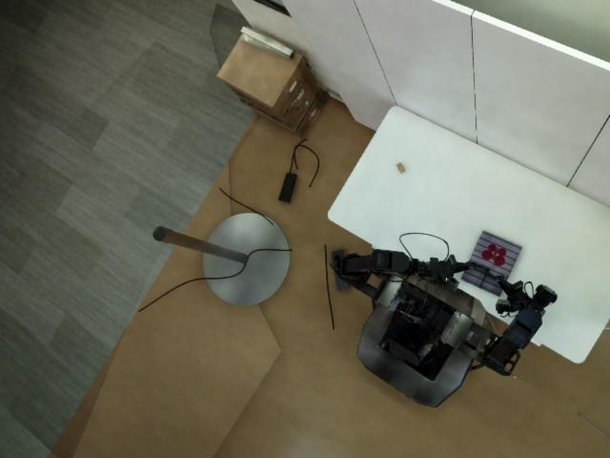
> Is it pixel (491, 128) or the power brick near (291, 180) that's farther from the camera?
the power brick near (291, 180)
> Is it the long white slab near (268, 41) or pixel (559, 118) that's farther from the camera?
the long white slab near (268, 41)
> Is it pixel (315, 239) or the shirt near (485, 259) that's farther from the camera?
pixel (315, 239)
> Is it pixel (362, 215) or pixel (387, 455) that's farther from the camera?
pixel (387, 455)
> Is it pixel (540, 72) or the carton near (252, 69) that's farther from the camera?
the carton near (252, 69)
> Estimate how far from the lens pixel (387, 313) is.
2.94 m
